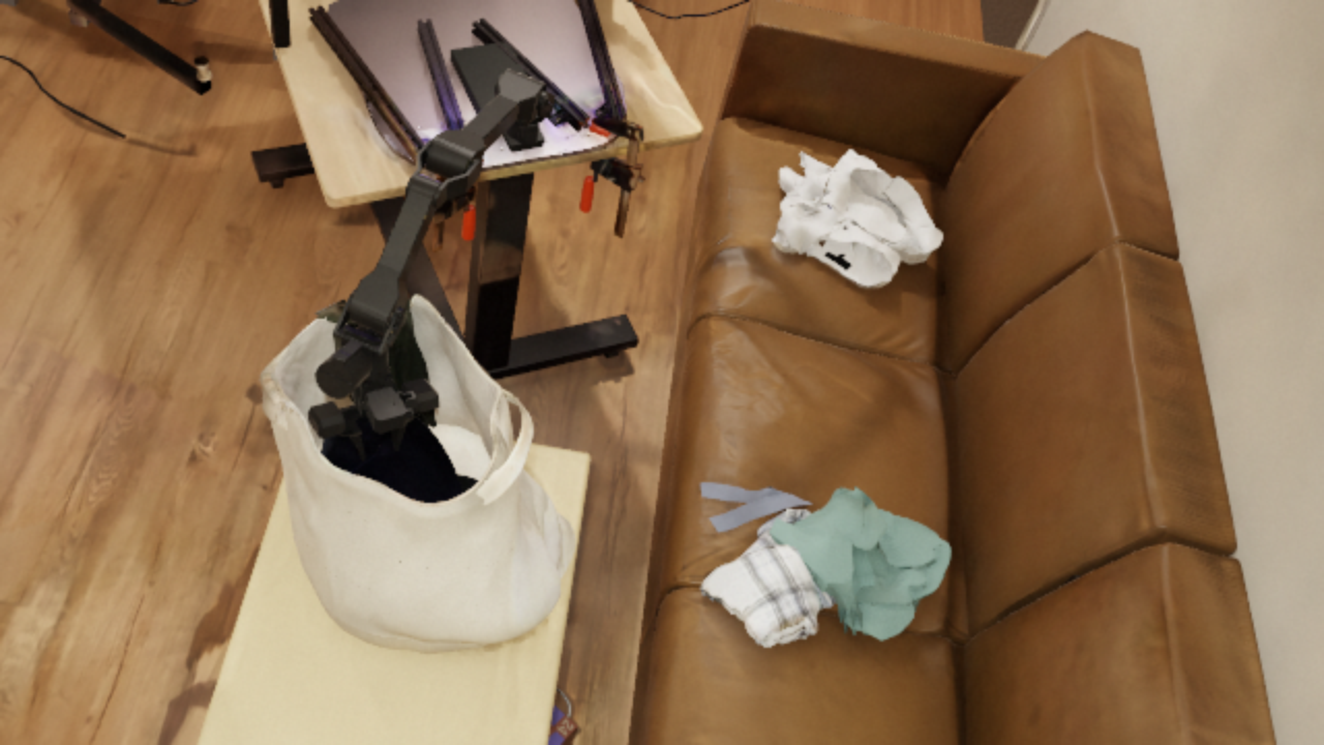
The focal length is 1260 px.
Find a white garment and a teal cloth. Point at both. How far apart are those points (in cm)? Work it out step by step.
White garment: at (836, 197), depth ≈ 252.8 cm
Teal cloth: at (867, 549), depth ≈ 205.6 cm
Offset in the image plane ≈ 64.1 cm
Depth offset = 252.8 - 205.6 = 47.2 cm
Distance = sqrt(offset in the image plane^2 + depth offset^2) = sqrt(64.1^2 + 47.2^2) = 79.6 cm
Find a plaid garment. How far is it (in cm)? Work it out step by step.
Pixel: (778, 617)
Edge pixels: (768, 488), (768, 647)
Size in pixels = 647 - 488 = 159 px
Real size ≈ 27.6 cm
Depth = focal length * real size / size in pixels = 1260 * 27.6 / 159 = 218.7 cm
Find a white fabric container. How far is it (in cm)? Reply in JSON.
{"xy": [433, 578], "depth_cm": 171.7}
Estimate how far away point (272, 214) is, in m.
2.974
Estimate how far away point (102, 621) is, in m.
2.337
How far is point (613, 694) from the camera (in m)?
2.435
